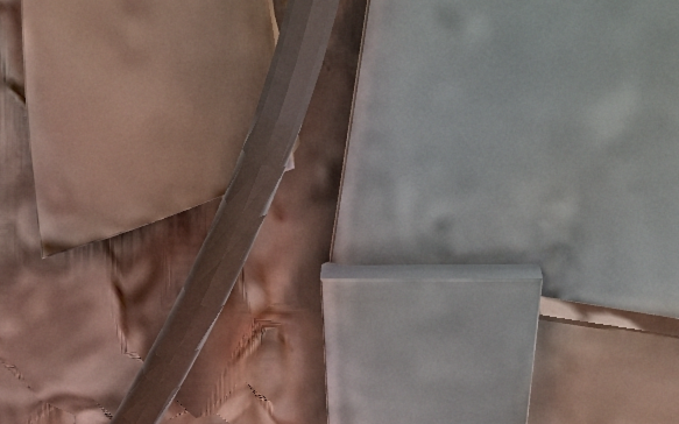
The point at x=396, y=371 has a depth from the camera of seven inches.
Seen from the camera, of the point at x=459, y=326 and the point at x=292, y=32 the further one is the point at x=459, y=326.
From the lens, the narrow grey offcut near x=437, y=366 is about seven inches away.
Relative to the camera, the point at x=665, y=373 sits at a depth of eight inches.
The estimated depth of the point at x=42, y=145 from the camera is seven inches.
